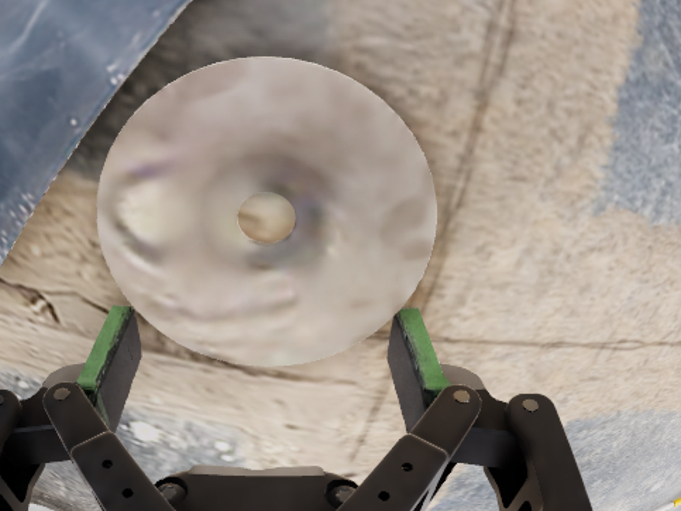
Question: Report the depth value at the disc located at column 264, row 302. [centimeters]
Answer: 14.6 centimeters

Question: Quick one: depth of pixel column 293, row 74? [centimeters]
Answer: 10.5 centimeters

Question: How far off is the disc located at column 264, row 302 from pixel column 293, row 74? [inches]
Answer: 2.9 inches

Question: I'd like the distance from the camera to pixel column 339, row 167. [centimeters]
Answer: 12.4 centimeters

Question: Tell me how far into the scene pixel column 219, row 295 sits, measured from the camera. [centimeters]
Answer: 14.1 centimeters

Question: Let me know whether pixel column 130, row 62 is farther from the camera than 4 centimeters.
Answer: yep

